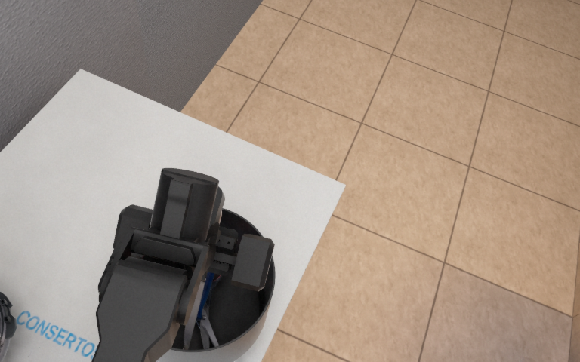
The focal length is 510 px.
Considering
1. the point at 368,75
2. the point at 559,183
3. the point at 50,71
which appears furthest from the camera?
the point at 368,75

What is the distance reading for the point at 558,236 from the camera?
1.817m

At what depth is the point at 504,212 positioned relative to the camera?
1.843 metres

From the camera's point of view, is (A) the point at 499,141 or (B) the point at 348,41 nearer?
(A) the point at 499,141

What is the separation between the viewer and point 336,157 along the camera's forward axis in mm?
1877

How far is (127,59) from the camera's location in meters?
1.377

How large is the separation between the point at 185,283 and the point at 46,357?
42.9 cm

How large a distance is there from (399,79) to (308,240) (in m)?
1.430

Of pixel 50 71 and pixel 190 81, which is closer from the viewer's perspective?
pixel 50 71

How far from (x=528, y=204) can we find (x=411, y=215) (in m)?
0.461

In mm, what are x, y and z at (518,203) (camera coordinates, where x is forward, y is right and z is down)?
(1874, 835, 81)

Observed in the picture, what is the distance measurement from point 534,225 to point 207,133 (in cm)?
135.8

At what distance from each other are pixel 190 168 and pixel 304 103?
1.131 meters

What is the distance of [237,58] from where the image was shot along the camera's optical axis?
2.088 meters

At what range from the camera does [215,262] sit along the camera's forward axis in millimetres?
614

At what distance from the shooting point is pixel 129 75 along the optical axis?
4.674ft

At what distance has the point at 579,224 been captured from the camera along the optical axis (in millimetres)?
1858

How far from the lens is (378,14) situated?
7.747 feet

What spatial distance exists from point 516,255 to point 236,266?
1432 mm

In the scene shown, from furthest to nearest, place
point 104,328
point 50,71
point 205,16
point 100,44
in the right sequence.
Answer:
point 205,16
point 100,44
point 50,71
point 104,328

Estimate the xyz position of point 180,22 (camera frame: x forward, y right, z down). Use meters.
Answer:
(1.592, -0.341, -0.494)

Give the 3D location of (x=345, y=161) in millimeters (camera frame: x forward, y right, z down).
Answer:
(1873, 203, -70)

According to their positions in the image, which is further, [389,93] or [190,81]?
[389,93]
